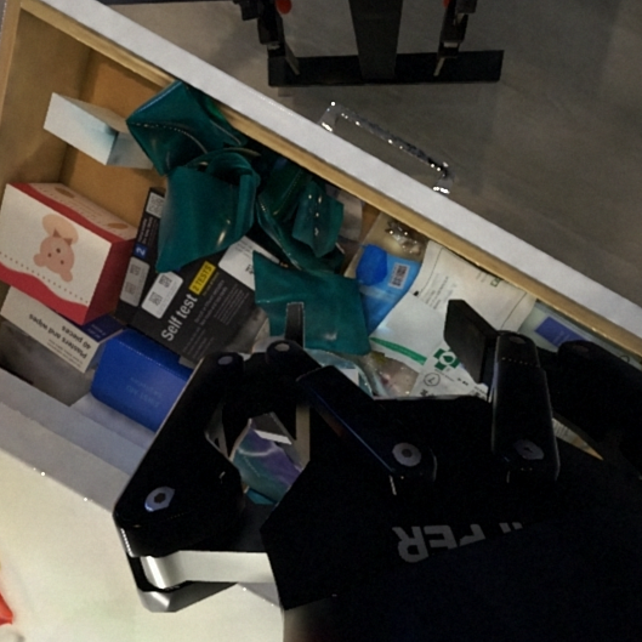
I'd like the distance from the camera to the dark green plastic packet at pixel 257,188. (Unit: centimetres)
Around 36.1 cm

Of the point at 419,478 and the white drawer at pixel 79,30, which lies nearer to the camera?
The point at 419,478

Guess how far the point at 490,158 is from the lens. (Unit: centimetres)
Around 96.9 cm

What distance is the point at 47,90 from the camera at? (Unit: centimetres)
Around 35.2 cm

